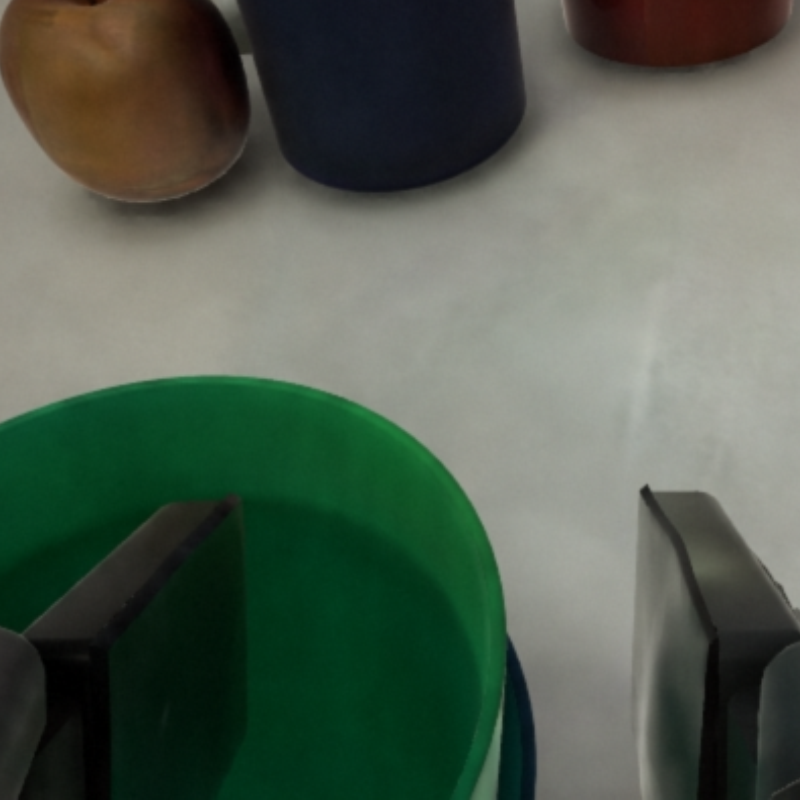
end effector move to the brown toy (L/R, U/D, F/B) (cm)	9.2 to the left, 6.8 up and 21.2 forward
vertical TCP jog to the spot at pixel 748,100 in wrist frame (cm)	6.4 up
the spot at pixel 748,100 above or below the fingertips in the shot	above
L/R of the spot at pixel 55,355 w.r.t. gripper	left
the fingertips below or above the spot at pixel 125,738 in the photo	above
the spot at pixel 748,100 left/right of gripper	right
